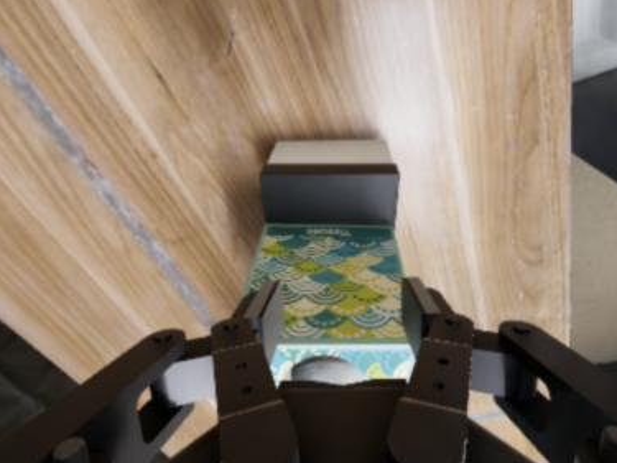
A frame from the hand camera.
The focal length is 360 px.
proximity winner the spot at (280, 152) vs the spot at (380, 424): the spot at (380, 424)
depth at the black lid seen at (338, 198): 0.297 m
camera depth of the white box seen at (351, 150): 0.329 m
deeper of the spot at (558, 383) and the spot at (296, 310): the spot at (296, 310)
